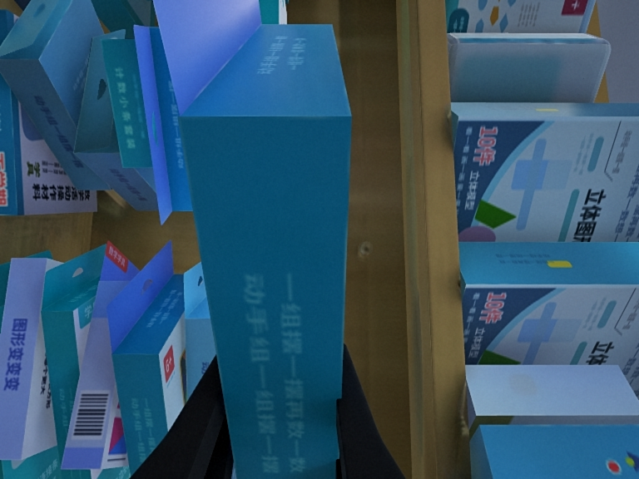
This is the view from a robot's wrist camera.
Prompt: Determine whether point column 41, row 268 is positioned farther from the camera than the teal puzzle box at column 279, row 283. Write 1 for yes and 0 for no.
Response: 1

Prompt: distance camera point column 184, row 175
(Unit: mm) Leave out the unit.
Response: 303

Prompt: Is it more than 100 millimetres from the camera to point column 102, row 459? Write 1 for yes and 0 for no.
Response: 1

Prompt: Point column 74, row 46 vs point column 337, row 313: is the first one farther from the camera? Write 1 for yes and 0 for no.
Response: 1

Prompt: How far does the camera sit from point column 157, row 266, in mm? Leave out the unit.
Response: 322

